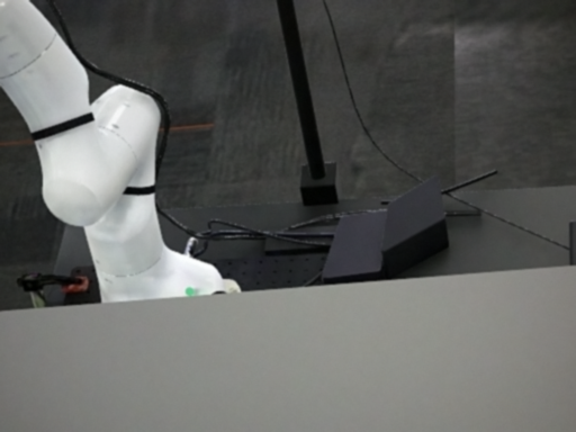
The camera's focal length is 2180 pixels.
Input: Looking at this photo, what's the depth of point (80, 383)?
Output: 2.23 m
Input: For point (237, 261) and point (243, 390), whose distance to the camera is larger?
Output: Point (237, 261)
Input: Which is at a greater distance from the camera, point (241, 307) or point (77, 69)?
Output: Point (77, 69)
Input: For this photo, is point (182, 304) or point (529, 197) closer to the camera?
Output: Point (182, 304)
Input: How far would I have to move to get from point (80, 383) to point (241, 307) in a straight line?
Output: 0.20 m
